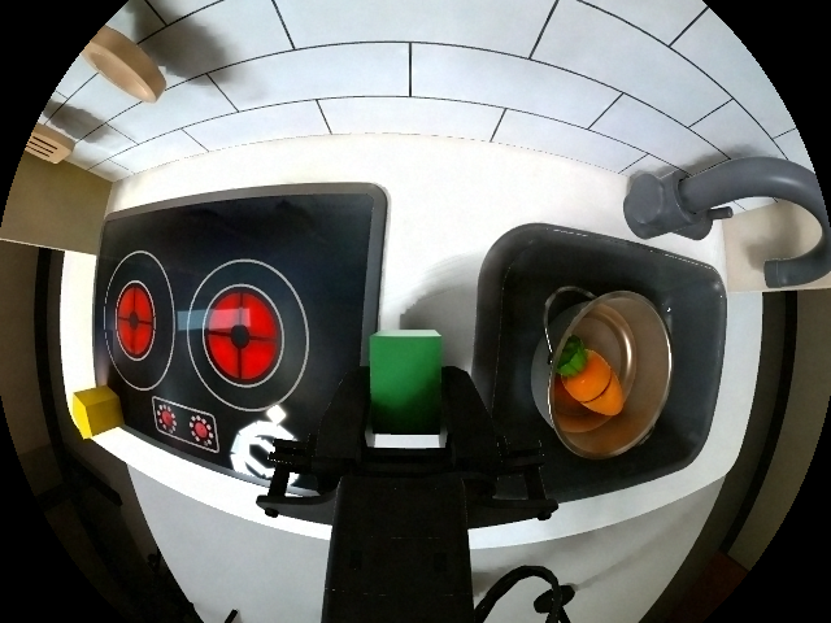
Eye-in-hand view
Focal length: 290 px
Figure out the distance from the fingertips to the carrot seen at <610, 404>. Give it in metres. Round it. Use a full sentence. The distance separating the carrot seen at <610, 404> from the fingertips is 0.17 m.
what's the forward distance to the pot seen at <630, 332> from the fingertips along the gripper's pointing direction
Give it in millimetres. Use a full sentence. The approach-axis offset between the TCP and the pot seen at <630, 332> is 72 mm.
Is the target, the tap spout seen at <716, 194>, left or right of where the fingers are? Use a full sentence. To bring the tool in line with the tap spout seen at <716, 194>, nudge it right.
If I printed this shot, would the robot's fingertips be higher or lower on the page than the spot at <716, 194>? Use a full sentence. The robot's fingertips are lower in the shot.
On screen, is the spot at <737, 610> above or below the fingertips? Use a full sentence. The spot at <737, 610> appears below the fingertips in the picture.
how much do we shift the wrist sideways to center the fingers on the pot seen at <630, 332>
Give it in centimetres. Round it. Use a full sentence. The left/right displacement of the pot seen at <630, 332> relative to the tool tip is 19 cm right.
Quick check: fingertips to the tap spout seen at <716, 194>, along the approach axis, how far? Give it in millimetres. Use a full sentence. Depth-wise, along the approach, the tap spout seen at <716, 194> lies in front of the fingers by 13 mm.
